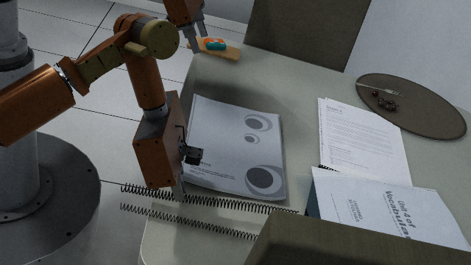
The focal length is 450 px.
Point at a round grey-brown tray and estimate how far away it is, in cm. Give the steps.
Location: (442, 118)
Edges: (357, 79), (465, 133)
Size in pixels = √((465 - 357)² + (133 - 79)²) = 121 px
Real size ≈ 34.1 cm
Distance = focal length × real size / size in pixels = 450 × 34.1 / 121 = 126.8 cm
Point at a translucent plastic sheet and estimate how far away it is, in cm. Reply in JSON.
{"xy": [303, 183], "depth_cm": 91.3}
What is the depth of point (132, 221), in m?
1.691
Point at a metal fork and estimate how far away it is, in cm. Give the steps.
Location: (388, 92)
Edges: (355, 83), (403, 95)
Size in pixels = √((403 - 355)² + (95 - 83)²) = 49 px
Real size ≈ 15.4 cm
Distance = focal length × real size / size in pixels = 450 × 15.4 / 49 = 141.4 cm
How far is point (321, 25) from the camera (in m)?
1.371
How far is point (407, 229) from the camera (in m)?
0.865
